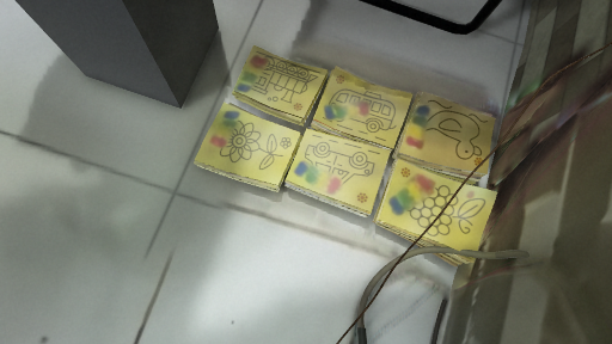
- the spot at pixel <242, 171> depth from viewpoint: 47cm
- camera range to the long curved cord near <432, 250>: 45cm
- the spot at pixel <603, 69> depth value: 38cm
